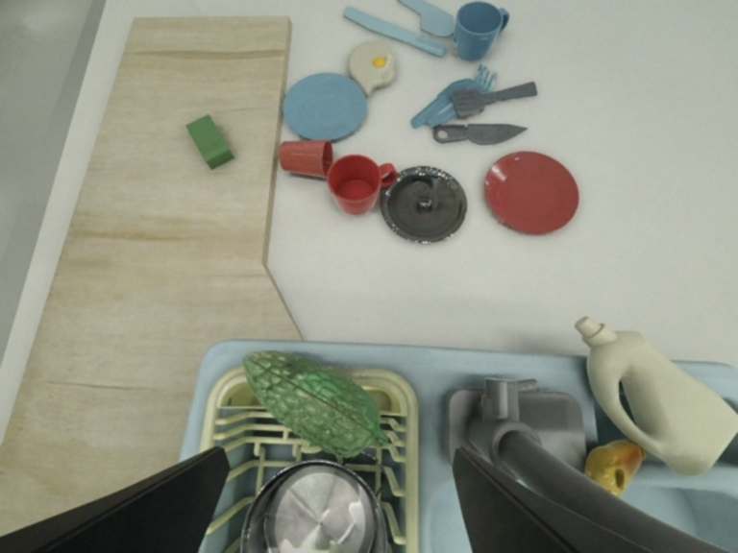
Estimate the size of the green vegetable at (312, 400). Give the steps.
Physical size ≈ 10.1 cm
Edge pixels: (243, 357), (384, 445)
Size in pixels = √((384 − 243)² + (445 − 357)²) = 166 px
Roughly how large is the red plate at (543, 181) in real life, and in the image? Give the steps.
Physical size ≈ 10.5 cm
Edge pixels: (484, 192), (578, 192)
Size in pixels = 578 − 484 = 94 px
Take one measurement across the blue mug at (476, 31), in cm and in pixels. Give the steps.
Physical size ≈ 5.4 cm
Edge pixels: (454, 24), (495, 37)
Size in pixels = √((495 − 454)² + (37 − 24)²) = 43 px
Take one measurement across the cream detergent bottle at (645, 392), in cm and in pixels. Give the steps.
Physical size ≈ 5.3 cm
Edge pixels: (618, 427), (670, 361)
Size in pixels = √((670 − 618)² + (427 − 361)²) = 84 px
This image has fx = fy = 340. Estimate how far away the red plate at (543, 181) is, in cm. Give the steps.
Distance = focal length × physical size / size in pixels = 340 × 10.5 / 94 = 38.0 cm
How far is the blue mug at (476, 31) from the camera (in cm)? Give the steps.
Distance = focal length × physical size / size in pixels = 340 × 5.4 / 43 = 42.7 cm
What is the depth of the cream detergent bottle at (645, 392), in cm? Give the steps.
Distance = focal length × physical size / size in pixels = 340 × 5.3 / 84 = 21.5 cm
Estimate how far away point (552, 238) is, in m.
0.370
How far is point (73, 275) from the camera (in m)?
0.354
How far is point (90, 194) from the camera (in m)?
0.383
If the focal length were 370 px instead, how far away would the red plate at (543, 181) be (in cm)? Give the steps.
Distance = focal length × physical size / size in pixels = 370 × 10.5 / 94 = 41.3 cm
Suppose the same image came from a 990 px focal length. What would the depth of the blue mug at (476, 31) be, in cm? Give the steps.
Distance = focal length × physical size / size in pixels = 990 × 5.4 / 43 = 124.3 cm
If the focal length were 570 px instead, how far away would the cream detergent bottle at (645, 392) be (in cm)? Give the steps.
Distance = focal length × physical size / size in pixels = 570 × 5.3 / 84 = 36.0 cm
